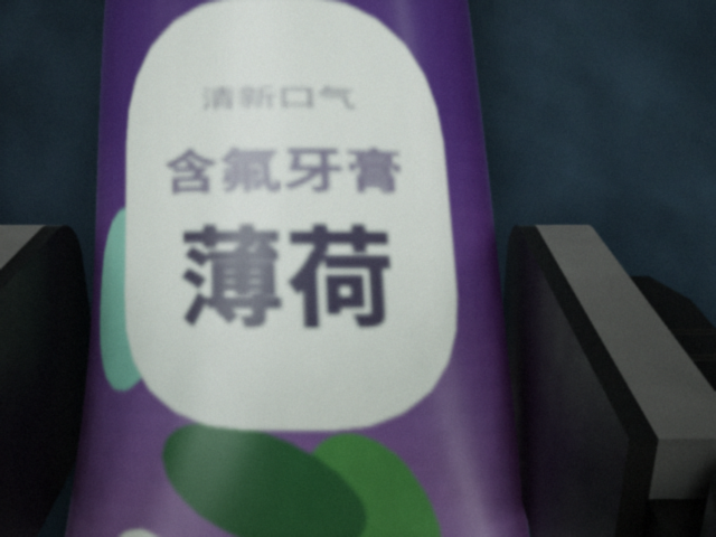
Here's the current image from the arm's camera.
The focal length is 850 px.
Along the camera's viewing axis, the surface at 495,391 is 7.4 centimeters out.
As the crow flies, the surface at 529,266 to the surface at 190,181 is 2.9 centimeters.
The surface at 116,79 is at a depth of 7.4 centimeters.
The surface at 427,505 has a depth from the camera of 7.1 centimeters.
